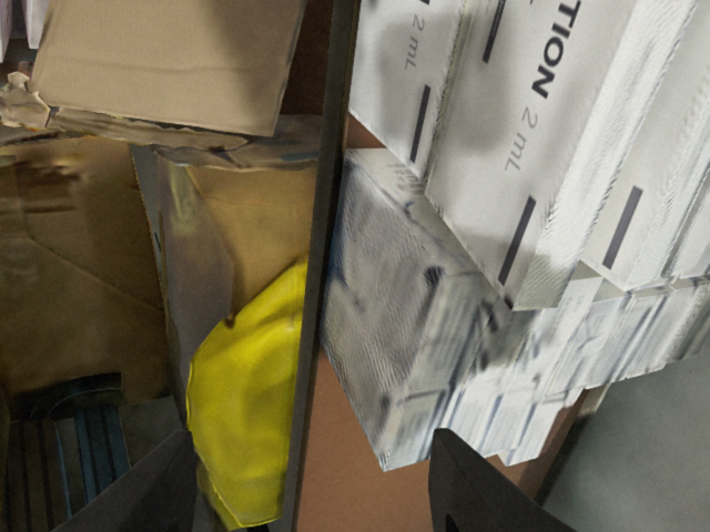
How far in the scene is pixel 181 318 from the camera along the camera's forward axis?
0.67 m

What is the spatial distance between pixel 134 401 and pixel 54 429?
10.6 cm

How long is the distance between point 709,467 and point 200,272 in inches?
18.92

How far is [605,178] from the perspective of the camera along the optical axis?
0.18 meters

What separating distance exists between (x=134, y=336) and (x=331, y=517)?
34.7 cm

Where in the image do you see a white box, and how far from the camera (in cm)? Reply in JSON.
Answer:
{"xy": [414, 62], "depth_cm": 24.7}

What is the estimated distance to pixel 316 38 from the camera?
66.4 cm

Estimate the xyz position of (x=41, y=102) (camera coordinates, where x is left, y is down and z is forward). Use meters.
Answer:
(0.249, -0.130, 0.483)

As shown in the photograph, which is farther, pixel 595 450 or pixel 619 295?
pixel 595 450

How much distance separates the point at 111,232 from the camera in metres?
0.63

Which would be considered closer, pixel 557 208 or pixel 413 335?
pixel 557 208

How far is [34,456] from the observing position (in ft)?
2.37

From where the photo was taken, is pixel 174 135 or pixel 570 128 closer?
pixel 570 128

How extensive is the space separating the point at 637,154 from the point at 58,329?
670 mm

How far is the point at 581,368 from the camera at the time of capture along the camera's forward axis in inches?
13.25

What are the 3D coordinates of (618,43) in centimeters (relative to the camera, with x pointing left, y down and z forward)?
(-6.6, -5.6, 15.3)

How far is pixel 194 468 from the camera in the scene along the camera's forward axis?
10.9cm

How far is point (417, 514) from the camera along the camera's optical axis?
0.63 meters
